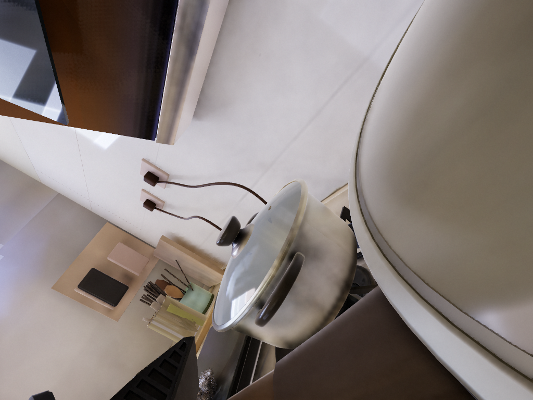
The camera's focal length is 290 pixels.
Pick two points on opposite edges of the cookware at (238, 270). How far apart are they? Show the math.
Physical size ≈ 20.2 cm
Edges: (212, 317), (286, 184)
Size in the image = √((286 − 212)² + (317 − 184)²) = 152 px
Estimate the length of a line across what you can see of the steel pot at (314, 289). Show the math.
Physical size ≈ 16.5 cm
Edges: (270, 344), (342, 219)
Size in the image = √((342 − 270)² + (344 − 219)²) = 144 px
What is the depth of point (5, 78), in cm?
33.7
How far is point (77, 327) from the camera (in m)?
1.183
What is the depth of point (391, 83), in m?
0.135
